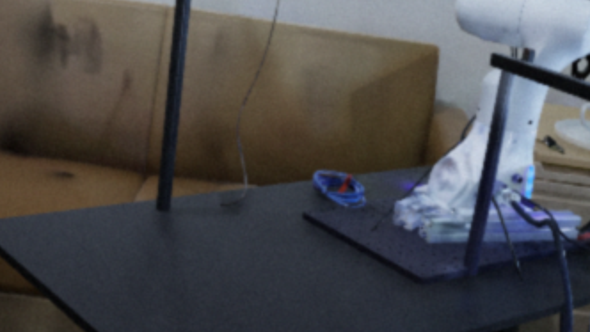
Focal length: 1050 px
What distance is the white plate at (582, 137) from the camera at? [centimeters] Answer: approximately 265 centimetres
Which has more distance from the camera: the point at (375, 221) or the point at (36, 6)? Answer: the point at (36, 6)
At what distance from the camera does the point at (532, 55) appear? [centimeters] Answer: approximately 159 centimetres
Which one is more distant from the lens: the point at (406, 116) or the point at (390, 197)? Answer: the point at (406, 116)
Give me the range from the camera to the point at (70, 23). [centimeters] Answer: approximately 285 centimetres
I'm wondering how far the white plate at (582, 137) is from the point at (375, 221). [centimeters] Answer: approximately 102 centimetres
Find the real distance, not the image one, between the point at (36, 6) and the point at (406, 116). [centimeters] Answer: approximately 103 centimetres
